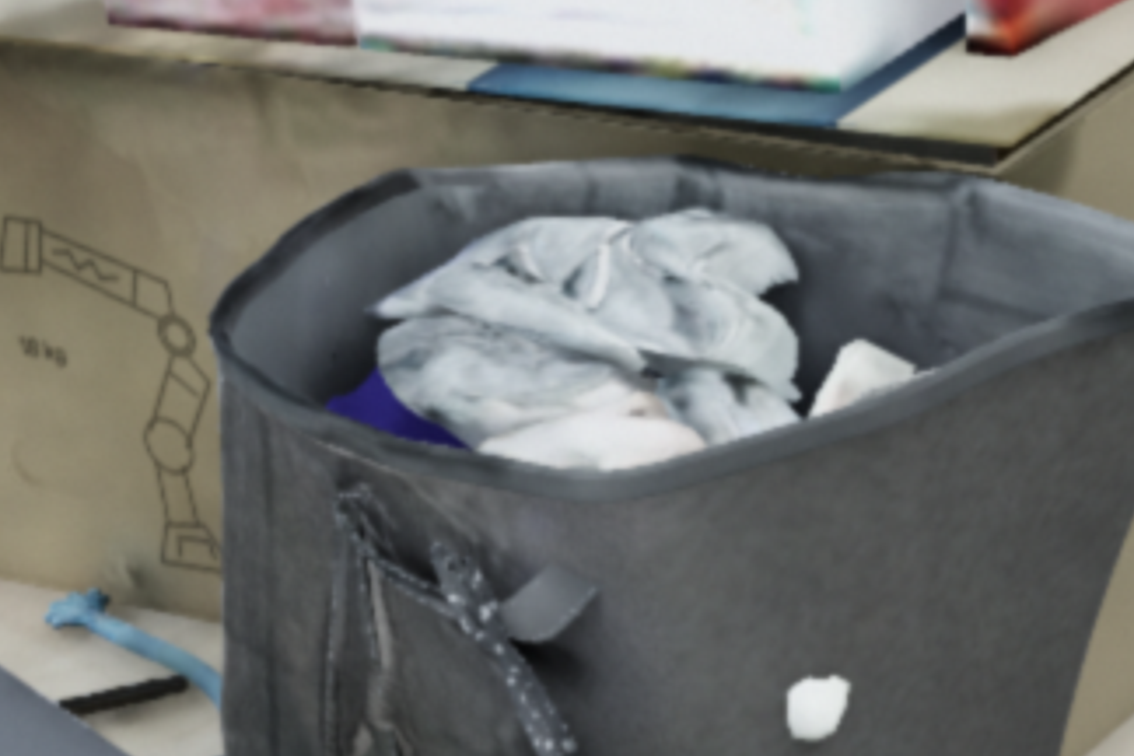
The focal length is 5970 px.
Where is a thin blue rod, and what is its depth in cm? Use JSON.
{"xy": [113, 631], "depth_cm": 309.8}
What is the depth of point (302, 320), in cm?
278.0
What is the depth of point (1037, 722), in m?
2.689
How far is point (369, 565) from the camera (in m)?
2.595
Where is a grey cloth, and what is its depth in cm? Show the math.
Pixel: (631, 292)
Edge pixels: (382, 337), (790, 326)
Size in the image = √((790 - 382)² + (337 - 326)²) = 408 px
Actual size ≈ 19.0 cm
Depth = focal length × actual size / size in the image = 5970 × 19.0 / 408 = 278.0 cm
